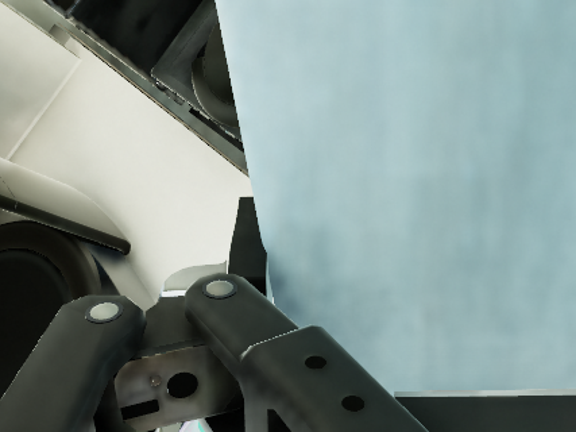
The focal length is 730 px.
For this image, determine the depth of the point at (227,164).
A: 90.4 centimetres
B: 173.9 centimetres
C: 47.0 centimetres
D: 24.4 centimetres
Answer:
C
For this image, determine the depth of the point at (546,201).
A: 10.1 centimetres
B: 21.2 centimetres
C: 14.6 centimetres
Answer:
A
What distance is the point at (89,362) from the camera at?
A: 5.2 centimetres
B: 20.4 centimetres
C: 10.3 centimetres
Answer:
C
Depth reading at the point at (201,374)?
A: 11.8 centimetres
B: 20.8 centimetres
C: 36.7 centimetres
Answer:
A
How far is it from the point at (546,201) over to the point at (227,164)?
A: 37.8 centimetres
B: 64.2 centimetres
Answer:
A
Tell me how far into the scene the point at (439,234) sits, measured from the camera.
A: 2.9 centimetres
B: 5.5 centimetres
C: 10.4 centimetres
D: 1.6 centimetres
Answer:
C
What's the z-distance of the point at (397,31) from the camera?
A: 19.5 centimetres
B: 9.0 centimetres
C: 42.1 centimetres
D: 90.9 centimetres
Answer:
B
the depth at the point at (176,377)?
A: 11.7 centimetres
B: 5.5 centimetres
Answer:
A
